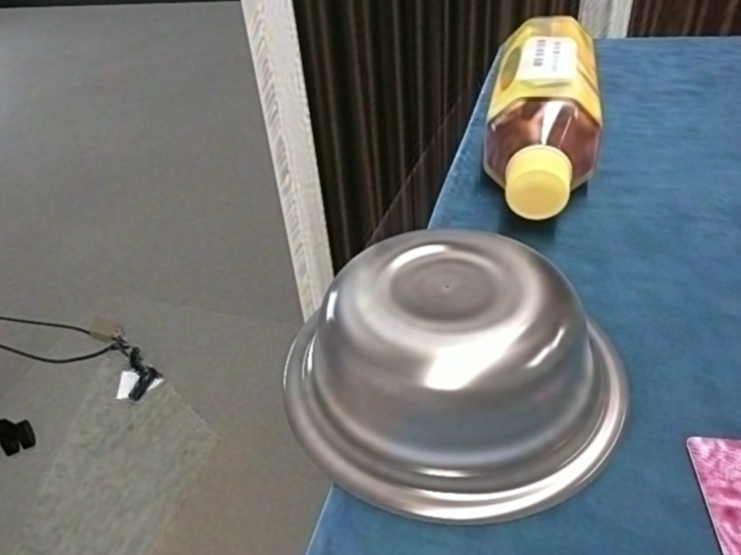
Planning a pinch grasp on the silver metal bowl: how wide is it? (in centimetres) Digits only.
11.1
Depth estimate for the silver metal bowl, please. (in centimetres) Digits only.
19.2
